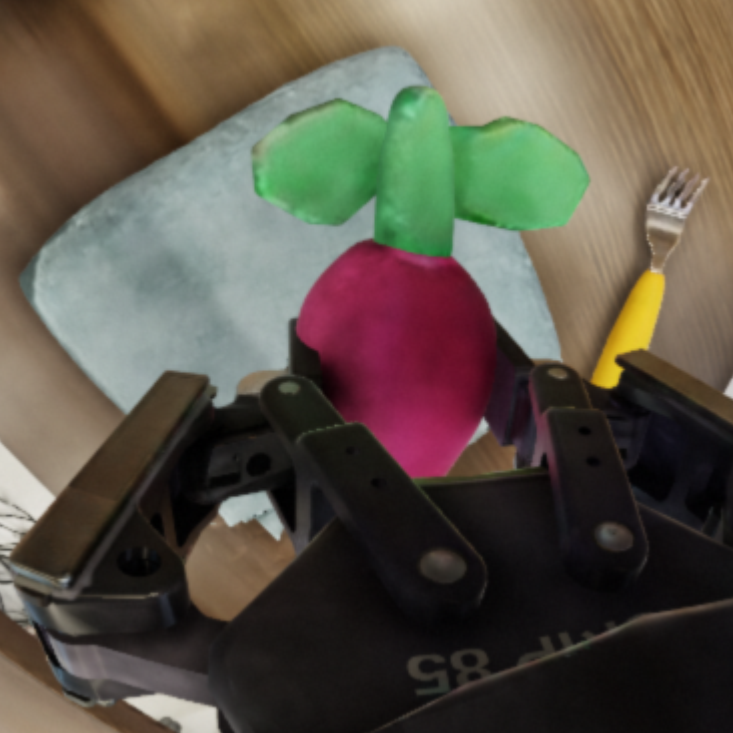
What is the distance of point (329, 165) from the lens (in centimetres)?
14.2

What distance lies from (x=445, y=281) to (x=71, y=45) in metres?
0.168

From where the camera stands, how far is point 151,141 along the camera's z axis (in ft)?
0.681

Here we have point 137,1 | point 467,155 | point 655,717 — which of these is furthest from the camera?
point 137,1

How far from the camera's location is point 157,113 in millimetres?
203

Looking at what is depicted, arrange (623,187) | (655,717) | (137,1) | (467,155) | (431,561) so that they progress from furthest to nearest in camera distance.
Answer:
(623,187)
(137,1)
(467,155)
(431,561)
(655,717)

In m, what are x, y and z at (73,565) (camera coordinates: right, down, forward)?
(-0.036, 0.027, 0.069)

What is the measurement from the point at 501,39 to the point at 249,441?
0.604ft

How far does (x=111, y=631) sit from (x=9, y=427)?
23.4 centimetres

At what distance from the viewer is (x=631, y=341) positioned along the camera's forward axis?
0.858 ft

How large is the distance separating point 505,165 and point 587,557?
9.9 centimetres

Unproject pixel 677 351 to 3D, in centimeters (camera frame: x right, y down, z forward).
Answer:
(16.4, -0.2, 29.1)

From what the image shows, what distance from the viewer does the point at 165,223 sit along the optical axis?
0.203 meters

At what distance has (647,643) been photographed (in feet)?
0.137

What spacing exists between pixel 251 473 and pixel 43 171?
16.6cm

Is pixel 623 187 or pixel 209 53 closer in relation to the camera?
pixel 209 53

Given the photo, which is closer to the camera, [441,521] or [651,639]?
[651,639]

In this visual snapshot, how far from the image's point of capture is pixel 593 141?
232mm

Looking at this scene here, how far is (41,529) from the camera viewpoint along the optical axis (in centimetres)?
7.4

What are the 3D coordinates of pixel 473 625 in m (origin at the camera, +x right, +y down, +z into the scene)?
(0.015, 0.034, 0.074)

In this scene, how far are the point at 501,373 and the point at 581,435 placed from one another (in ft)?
0.152

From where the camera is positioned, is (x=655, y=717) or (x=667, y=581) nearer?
(x=655, y=717)

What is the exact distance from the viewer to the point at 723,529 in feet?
0.317
